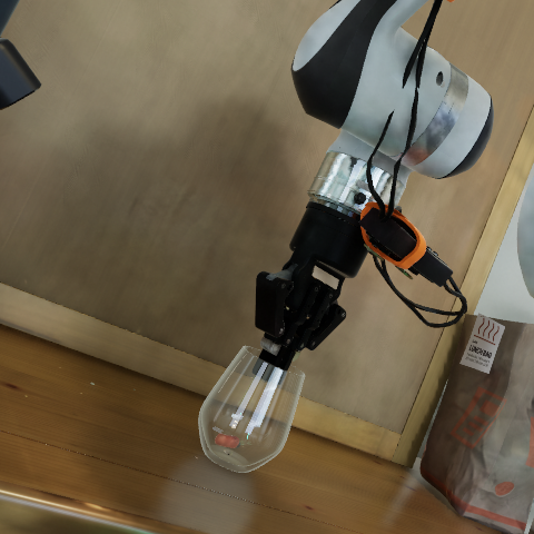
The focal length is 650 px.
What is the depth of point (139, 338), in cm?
81.3
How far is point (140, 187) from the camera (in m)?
0.802
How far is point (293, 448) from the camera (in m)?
0.817
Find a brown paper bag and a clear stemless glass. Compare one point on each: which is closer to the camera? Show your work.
Brown paper bag: pixel (477, 418), depth: about 90.9 cm
Clear stemless glass: pixel (266, 391), depth: about 61.5 cm
Comparison: 61.5 < 90.9
Answer: clear stemless glass
